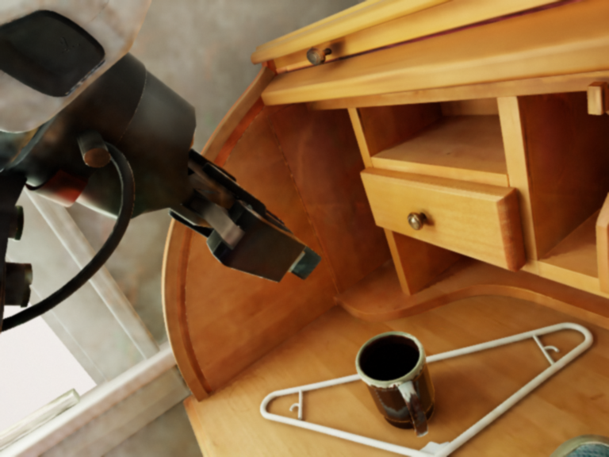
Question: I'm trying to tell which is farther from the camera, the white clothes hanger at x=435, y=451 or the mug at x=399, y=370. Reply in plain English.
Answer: The mug is further away.

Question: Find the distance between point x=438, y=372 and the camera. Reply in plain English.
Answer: Roughly 49.7 cm from the viewpoint.

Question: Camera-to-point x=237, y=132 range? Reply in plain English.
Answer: Close to 54.1 cm.

